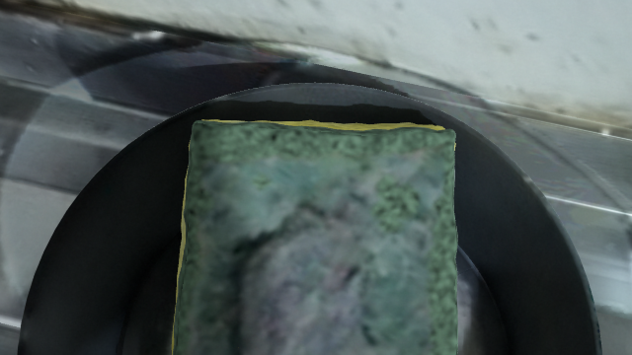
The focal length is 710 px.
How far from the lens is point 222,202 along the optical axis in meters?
0.184

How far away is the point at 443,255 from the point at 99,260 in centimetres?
9.9

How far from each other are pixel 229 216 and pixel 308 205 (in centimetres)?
2.1

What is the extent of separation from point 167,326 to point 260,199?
0.189 feet

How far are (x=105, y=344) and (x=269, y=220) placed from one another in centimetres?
6.7

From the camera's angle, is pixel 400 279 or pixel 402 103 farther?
pixel 402 103

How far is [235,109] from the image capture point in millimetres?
214

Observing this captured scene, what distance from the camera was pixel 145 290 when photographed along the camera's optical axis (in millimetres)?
219

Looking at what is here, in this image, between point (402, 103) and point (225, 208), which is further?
point (402, 103)

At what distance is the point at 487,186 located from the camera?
210 mm

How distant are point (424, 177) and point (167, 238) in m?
0.088

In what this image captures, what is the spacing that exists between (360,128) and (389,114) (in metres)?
0.017

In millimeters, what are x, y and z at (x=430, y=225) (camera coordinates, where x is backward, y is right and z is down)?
(-185, 30, 12)

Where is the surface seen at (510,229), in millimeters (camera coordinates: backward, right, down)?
(-209, 57, 15)

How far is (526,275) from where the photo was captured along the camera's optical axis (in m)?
0.207

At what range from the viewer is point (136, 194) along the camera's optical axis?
21.3cm

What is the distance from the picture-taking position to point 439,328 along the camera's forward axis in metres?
0.180

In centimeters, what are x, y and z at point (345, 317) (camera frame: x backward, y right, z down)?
(-18.0, 0.7, 3.5)

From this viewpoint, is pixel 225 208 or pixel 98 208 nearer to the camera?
pixel 225 208

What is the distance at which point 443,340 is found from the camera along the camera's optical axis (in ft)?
0.587

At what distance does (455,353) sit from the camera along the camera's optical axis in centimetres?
17.9
